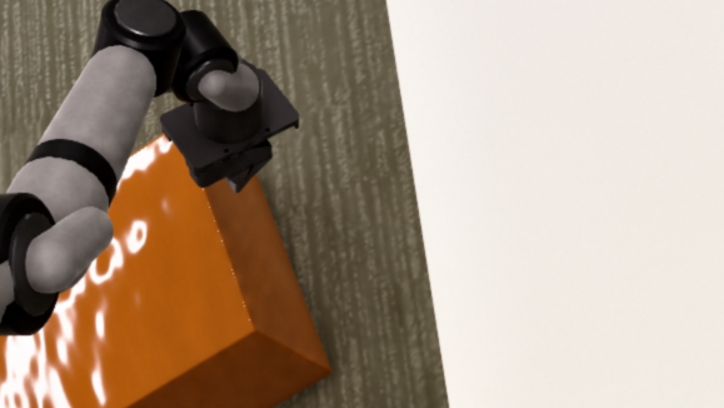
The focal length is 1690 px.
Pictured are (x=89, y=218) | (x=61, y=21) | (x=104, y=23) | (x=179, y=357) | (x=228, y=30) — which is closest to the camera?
(x=89, y=218)

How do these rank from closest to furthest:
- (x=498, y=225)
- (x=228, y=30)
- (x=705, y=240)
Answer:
(x=705, y=240)
(x=498, y=225)
(x=228, y=30)

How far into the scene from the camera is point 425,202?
0.726 m

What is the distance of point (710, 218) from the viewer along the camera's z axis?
0.663 meters

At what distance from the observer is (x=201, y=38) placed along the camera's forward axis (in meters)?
1.298

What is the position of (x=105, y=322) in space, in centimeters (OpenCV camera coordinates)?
(-25.0, 11.5, 165.2)

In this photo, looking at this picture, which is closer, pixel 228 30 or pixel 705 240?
pixel 705 240

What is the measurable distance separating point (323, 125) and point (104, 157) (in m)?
0.671

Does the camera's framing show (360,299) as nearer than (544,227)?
No

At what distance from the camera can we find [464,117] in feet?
2.402

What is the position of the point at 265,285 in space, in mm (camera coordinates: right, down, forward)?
(-94, 80, 1658)

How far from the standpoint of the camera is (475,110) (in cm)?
73.1

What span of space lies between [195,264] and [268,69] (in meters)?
0.325

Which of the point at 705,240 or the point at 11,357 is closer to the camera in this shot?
the point at 705,240

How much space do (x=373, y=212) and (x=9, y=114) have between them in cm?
53.5

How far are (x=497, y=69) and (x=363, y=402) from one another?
97.2cm

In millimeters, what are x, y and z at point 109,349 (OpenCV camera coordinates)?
(-245, 141, 1638)

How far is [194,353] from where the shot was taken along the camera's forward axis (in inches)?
62.60

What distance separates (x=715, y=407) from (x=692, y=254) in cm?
6.2

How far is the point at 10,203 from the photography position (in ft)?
3.340

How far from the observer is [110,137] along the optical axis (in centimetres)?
116.3

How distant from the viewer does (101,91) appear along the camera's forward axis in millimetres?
1188

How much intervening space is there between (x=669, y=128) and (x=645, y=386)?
107 mm
